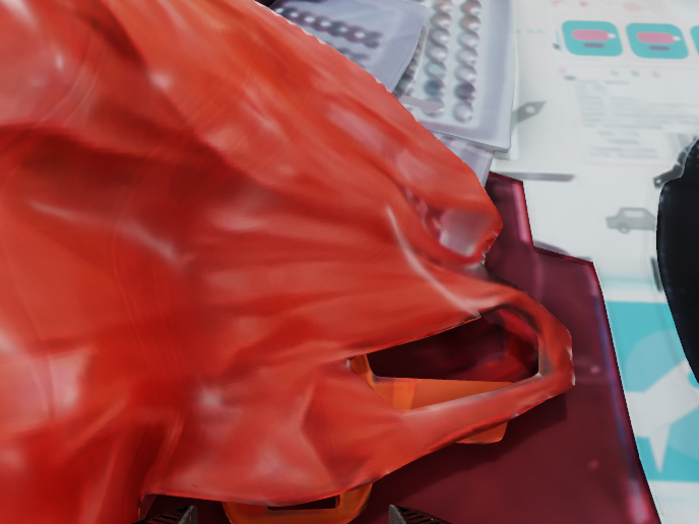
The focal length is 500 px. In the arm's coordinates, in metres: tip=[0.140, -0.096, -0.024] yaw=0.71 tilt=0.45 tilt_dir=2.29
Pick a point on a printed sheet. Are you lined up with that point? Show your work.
Printed sheet: pixel (590, 121)
Going straight down, the gripper lands at: (293, 506)
Error right in the picture ≈ 0.140 m
Error up in the picture ≈ 0.164 m
Picture right, in the arm's axes = (cos(yaw), sin(yaw)) = (cos(0.71), sin(0.71)) = (0.758, 0.652)
Picture up, in the arm's axes = (-sin(yaw), cos(yaw)) = (-0.652, 0.758)
Move = error right × picture right + error up × picture up = 0.140 × (0.758, 0.652) + 0.164 × (-0.652, 0.758) = (-0.001, 0.216) m
Target = tip + move = (0.140, -0.096) + (-0.001, 0.216) = (0.139, 0.120) m
Distance to move = √((-0.001)² + 0.216²) = 0.216 m
Lined up (within 0.02 m)? 0.216 ≥ 0.02, so no
